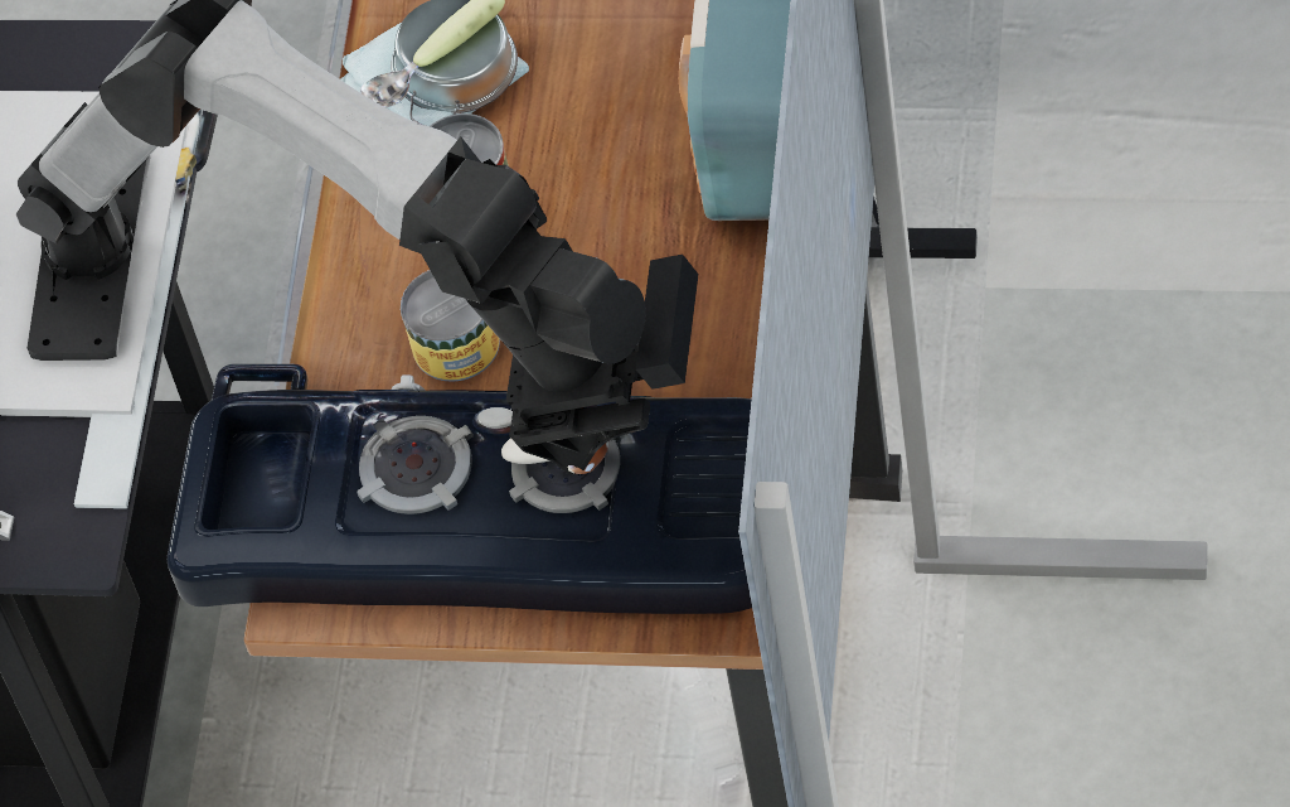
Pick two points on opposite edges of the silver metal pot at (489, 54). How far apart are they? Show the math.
Physical span: about 4.9 cm
Opposite edges: (446, 54), (481, 106)
Span in pixels = sqrt((481 - 446)^2 + (106 - 54)^2) = 63 px
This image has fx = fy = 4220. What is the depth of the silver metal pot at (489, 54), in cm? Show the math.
Distance from the camera = focal length * physical span / span in pixels = 4220 * 4.9 / 63 = 328.2 cm
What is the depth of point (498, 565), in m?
2.995
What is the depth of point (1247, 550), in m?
3.773
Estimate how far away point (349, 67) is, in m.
3.306
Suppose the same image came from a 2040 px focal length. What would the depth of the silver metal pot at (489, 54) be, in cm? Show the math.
Distance from the camera = focal length * physical span / span in pixels = 2040 * 4.9 / 63 = 158.7 cm
